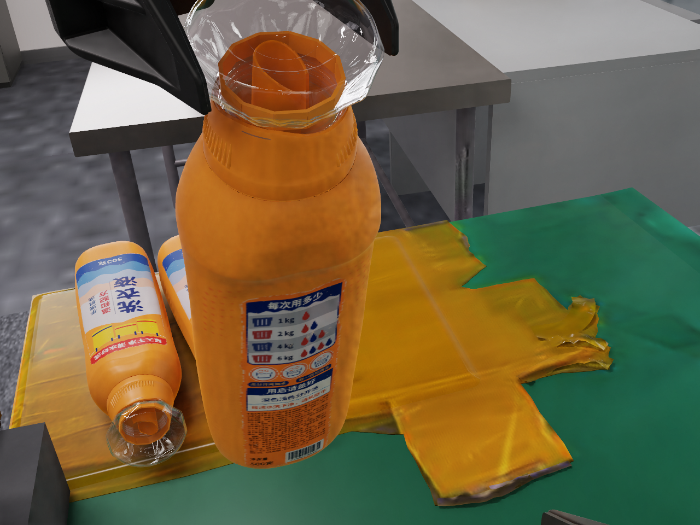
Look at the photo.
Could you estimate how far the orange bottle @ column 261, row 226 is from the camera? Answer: 26.4 cm
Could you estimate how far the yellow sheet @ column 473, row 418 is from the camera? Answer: 67.1 cm
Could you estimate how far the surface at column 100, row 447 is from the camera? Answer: 66.1 cm
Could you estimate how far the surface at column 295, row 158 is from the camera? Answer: 24.9 cm
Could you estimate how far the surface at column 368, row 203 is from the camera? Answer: 28.4 cm
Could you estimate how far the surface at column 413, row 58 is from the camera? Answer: 151.1 cm
